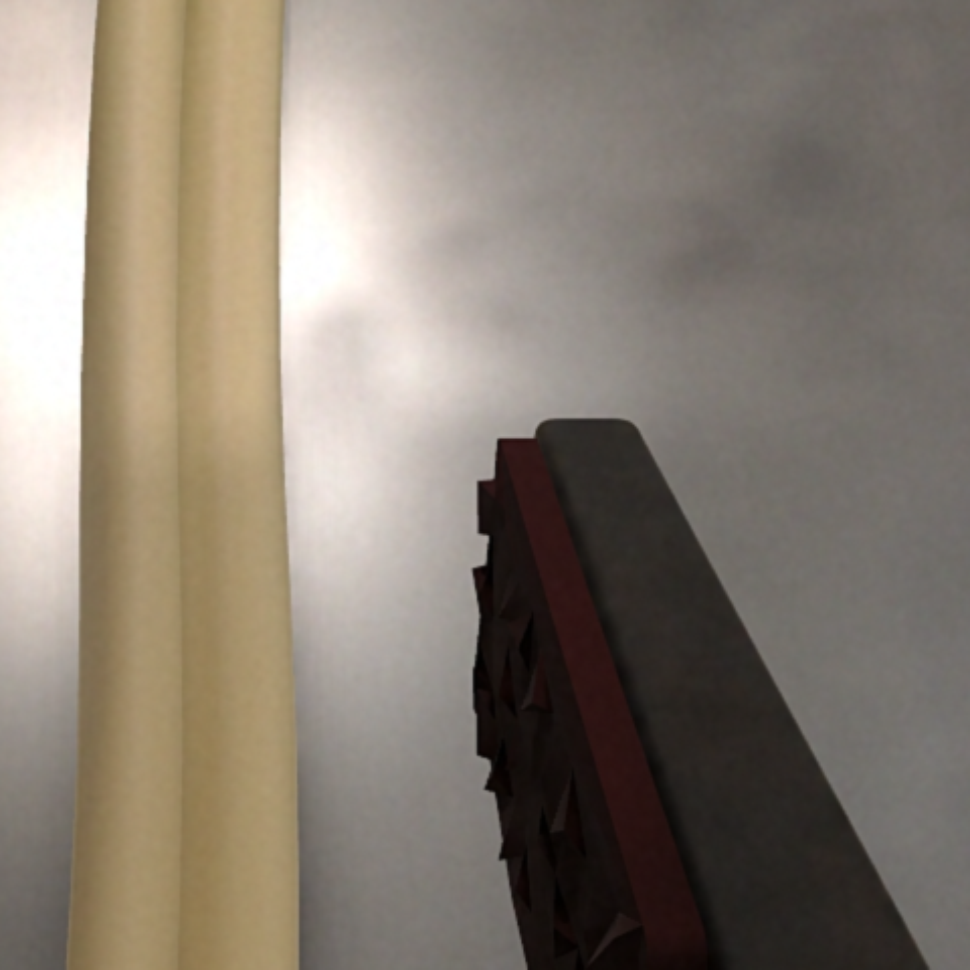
Q: Which of the spot at (136, 912) and the spot at (140, 17) has the smaller distance to the fingertips? Answer in JSON.
A: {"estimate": "spot at (136, 912)"}
Q: In a straight line, how far is the spot at (77, 878) from the fingertips, in inches? Answer in JSON.
A: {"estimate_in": 2.3}
